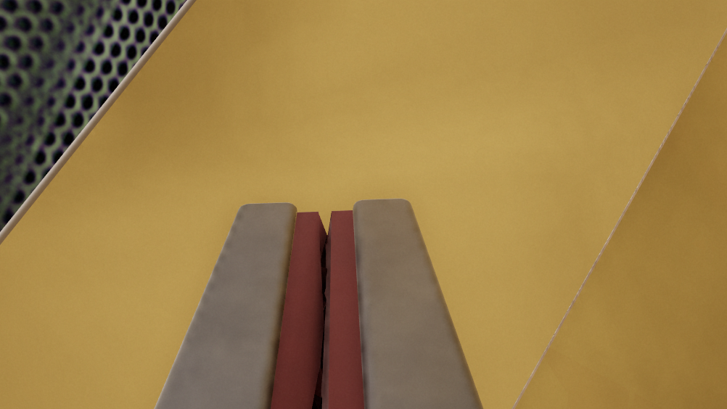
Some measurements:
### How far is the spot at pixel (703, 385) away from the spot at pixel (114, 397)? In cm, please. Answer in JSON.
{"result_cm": 17.7}

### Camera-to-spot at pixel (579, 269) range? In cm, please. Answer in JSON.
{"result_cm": 15.0}

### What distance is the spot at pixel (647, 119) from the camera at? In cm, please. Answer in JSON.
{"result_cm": 15.8}

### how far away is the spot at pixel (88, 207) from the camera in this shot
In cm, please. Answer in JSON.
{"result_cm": 11.7}

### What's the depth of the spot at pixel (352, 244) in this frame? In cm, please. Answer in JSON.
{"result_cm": 6.2}

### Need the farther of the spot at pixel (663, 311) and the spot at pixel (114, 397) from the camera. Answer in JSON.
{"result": "spot at pixel (663, 311)"}

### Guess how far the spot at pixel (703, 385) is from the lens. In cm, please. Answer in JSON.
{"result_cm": 22.4}

